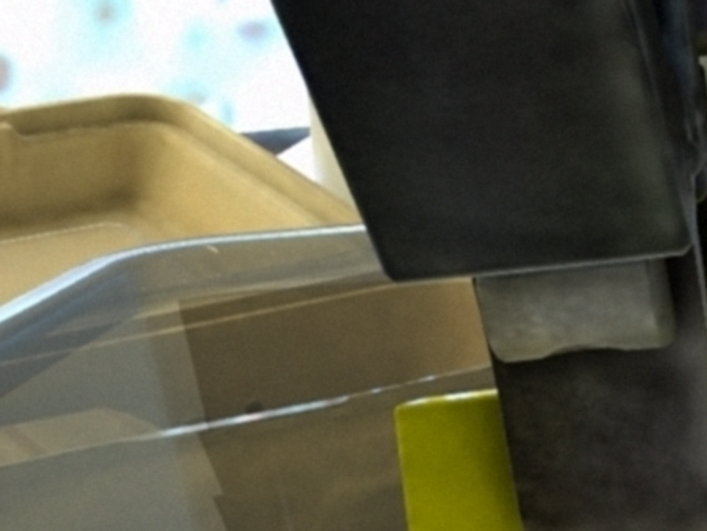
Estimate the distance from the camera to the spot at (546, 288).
Around 0.261 m.
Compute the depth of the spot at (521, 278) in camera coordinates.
Around 0.261 m.
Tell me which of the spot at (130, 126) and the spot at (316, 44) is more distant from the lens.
The spot at (130, 126).
